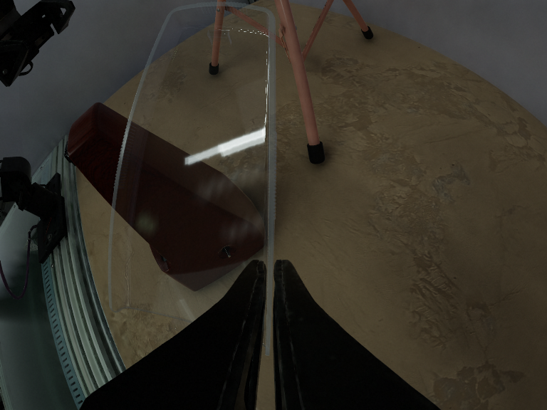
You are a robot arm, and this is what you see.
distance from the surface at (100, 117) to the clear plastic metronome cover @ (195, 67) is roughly 77 millimeters
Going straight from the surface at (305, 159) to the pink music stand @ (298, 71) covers 108 millimeters.
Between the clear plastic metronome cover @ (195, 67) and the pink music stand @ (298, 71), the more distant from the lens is the pink music stand.
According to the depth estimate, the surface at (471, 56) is 289 millimeters from the camera.
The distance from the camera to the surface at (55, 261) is 353 millimeters.
